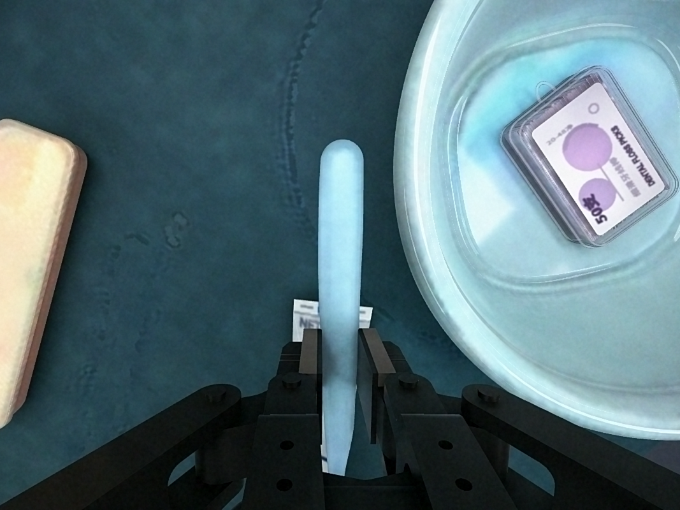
How much distance separates the camera from the light blue toothbrush at (341, 301)? Answer in a sentence.

The distance between the lens and the light blue toothbrush at (341, 301) is 5.3 in.

Estimate the distance between the camera and the spot at pixel (49, 241). Answer in a sentence.

The spot at pixel (49, 241) lies at roughly 8.8 in from the camera.

Estimate depth: the spot at pixel (471, 264). Answer in a sentence.

The distance between the lens and the spot at pixel (471, 264) is 10.5 in.

how far behind the spot at pixel (394, 480), depth-wise, is the spot at pixel (9, 134)? Answer in a sentence.

Seen from the camera, the spot at pixel (9, 134) lies further off than the spot at pixel (394, 480) by about 5.7 in.

Along the viewing direction, how far away is the spot at pixel (393, 354)? Answer in a sentence.

From where the picture was taken, the spot at pixel (393, 354) is about 5.0 in away.

